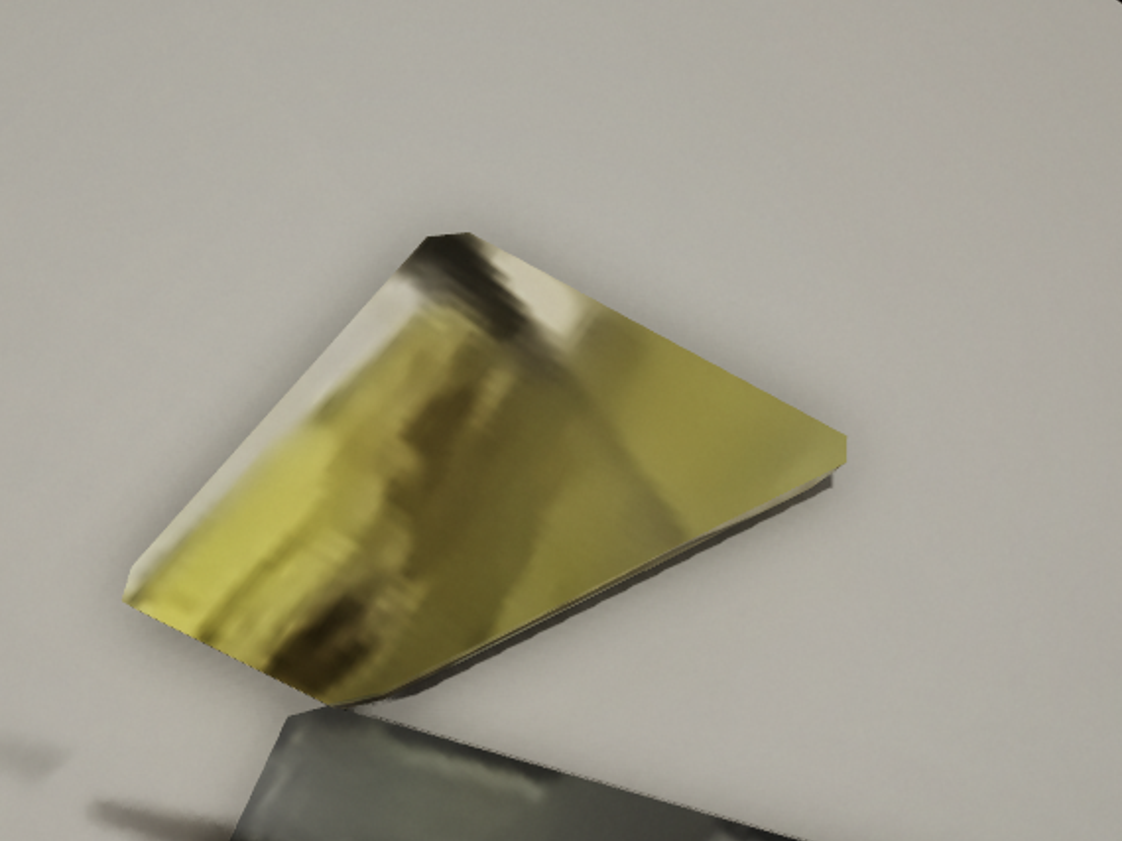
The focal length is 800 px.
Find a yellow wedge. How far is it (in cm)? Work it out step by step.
Position in the image: (357, 530)
Endpoints: (321, 701), (652, 330)
Apparent size = √((652 - 321)² + (701 - 330)²) = 497 px
Real size ≈ 5.1 cm
Distance from the camera = focal length · real size / apparent size = 800 · 5.1 / 497 = 8.2 cm
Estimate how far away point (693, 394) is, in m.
0.088
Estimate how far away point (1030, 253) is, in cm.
11.4
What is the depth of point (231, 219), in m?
0.094
